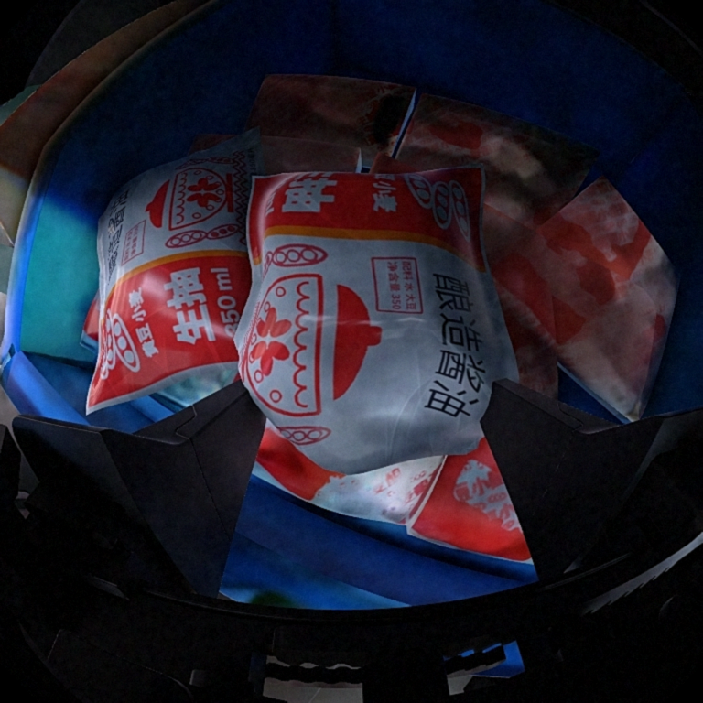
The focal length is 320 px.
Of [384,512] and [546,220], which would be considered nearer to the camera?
[384,512]

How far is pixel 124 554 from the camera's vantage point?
0.117 ft

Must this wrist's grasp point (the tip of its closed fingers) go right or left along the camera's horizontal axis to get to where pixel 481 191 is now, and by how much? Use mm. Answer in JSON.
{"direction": "right", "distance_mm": 47}

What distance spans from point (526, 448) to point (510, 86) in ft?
1.137

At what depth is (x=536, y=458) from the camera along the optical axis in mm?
72

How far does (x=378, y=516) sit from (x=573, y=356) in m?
0.140

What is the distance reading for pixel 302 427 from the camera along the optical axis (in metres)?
0.088

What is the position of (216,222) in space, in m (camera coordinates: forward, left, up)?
(0.122, 0.057, 0.055)

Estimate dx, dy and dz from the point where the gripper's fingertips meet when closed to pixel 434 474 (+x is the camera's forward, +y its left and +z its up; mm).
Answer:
(26, -32, -44)

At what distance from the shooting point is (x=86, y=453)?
0.035 metres

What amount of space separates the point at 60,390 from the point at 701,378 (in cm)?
34.1

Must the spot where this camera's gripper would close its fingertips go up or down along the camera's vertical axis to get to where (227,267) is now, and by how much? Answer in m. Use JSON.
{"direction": "up", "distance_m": 0.045}

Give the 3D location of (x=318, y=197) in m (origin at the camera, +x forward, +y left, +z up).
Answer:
(0.092, 0.010, 0.047)

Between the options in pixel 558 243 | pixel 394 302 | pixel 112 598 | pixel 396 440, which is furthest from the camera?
pixel 558 243

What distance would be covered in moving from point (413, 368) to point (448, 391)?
1.6cm

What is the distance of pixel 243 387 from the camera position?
3.48 inches

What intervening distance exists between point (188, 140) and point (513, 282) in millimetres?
228

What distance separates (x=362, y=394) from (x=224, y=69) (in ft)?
0.807

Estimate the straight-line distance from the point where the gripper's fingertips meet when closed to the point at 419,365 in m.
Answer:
0.025

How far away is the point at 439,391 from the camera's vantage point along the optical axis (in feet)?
0.324

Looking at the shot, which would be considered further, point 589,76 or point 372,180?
point 589,76

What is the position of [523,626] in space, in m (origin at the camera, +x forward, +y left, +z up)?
(0.023, -0.019, -0.031)

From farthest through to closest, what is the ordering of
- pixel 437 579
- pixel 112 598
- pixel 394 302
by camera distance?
pixel 437 579
pixel 394 302
pixel 112 598

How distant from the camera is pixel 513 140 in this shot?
0.509ft

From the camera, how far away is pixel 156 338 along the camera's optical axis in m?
0.109

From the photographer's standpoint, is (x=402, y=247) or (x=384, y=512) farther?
(x=384, y=512)

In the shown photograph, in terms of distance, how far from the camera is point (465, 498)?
12.4 cm
